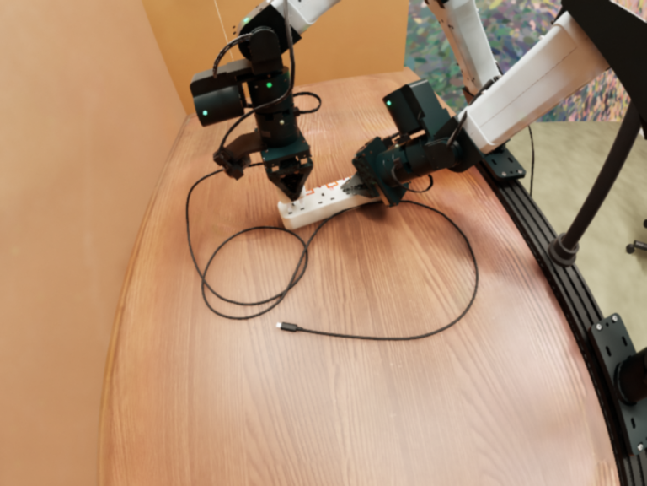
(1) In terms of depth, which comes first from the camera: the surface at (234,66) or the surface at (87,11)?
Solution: surface at (234,66)
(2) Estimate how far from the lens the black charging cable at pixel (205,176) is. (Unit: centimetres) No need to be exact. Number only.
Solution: 47
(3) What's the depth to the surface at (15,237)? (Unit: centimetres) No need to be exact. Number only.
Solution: 28
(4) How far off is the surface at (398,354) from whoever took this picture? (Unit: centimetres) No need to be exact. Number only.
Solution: 38
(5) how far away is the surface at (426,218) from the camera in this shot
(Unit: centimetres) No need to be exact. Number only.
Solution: 51
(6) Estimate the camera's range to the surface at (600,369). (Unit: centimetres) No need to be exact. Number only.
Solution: 28
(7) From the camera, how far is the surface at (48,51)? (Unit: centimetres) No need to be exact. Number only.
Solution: 31
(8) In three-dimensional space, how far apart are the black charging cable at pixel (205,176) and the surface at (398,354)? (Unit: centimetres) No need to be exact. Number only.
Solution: 39
